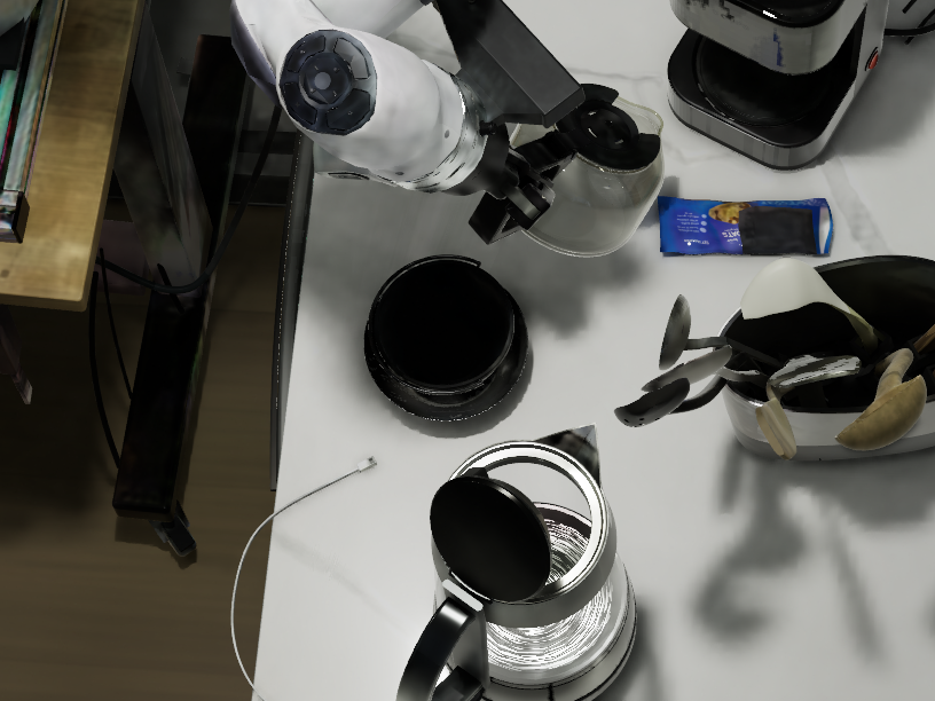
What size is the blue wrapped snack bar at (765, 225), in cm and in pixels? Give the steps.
Actual size ~ 14.0 cm
Opposite edges: (660, 224), (832, 227)
Apparent size = sqrt((832 - 660)**2 + (227 - 224)**2) = 172 px
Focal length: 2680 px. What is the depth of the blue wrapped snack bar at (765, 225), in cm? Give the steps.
Depth = focal length * actual size / apparent size = 2680 * 14.0 / 172 = 218.1 cm
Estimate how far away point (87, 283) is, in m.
2.44
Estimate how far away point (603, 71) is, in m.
2.26
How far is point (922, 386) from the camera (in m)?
1.82
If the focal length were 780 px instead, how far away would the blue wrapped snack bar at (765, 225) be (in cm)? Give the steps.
Depth = focal length * actual size / apparent size = 780 * 14.0 / 172 = 63.5 cm
